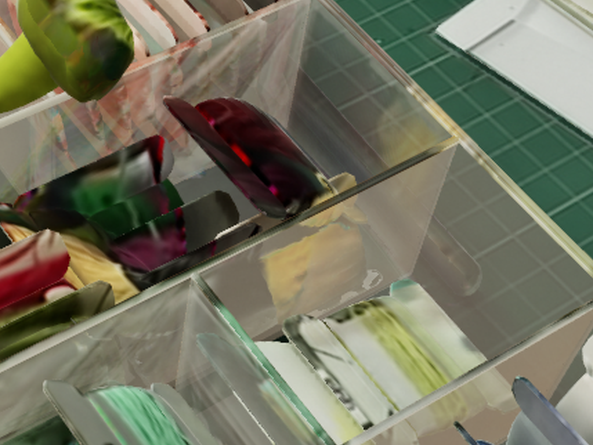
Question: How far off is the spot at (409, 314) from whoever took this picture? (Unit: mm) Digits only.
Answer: 283

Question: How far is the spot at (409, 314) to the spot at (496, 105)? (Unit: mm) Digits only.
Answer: 75

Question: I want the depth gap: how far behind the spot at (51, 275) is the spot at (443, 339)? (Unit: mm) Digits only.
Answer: 40

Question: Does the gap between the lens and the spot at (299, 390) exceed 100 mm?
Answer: Yes

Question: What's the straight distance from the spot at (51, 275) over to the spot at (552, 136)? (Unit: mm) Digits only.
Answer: 140

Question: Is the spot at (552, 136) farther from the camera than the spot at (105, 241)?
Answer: Yes

